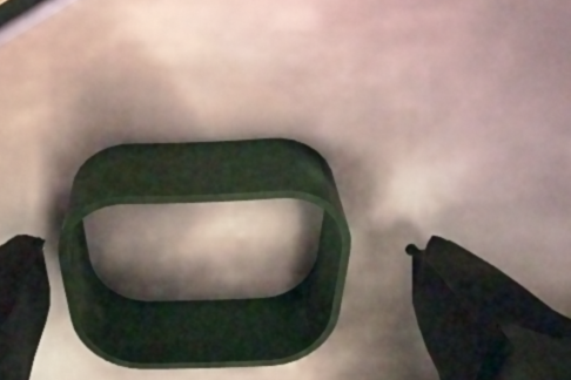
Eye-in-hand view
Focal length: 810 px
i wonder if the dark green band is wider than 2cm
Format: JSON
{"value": true}

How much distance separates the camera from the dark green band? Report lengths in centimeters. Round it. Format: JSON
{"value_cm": 15}

